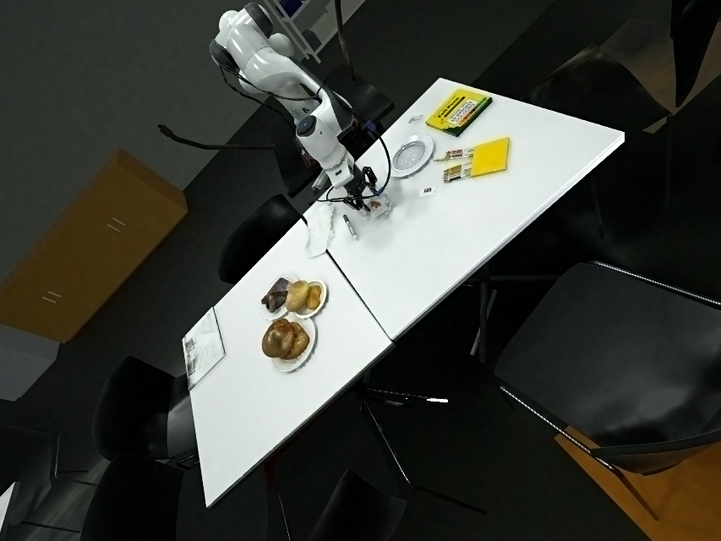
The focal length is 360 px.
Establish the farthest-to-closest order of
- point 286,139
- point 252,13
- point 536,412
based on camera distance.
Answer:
point 286,139
point 252,13
point 536,412

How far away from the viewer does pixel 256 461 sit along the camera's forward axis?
3.362 feet

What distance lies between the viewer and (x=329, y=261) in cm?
127.3

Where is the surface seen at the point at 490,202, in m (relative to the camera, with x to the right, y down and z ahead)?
(0.355, -0.186, 1.017)

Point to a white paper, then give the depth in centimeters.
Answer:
[324,222], 138.1 centimeters

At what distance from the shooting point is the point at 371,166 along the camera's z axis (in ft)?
4.62

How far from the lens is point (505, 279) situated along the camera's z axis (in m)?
1.62

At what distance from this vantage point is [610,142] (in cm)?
90.9

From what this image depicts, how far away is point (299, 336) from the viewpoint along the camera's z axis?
1124 mm

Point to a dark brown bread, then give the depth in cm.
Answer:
(275,302), 128.8 cm

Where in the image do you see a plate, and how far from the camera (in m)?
(308, 325), 1.162 m

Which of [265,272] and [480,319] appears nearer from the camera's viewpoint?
[265,272]

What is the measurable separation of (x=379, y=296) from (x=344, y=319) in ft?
0.43

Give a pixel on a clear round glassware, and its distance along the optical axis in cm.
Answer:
(411,150), 126.3 cm

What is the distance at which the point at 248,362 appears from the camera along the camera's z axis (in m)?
1.25

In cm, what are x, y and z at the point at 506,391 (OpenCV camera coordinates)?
(40.7, 33.9, 104.1)

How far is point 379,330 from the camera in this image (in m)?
1.01

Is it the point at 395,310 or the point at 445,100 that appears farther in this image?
the point at 445,100

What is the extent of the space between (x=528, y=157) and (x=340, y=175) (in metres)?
0.52

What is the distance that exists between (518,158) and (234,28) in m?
0.87

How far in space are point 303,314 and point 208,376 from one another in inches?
18.86
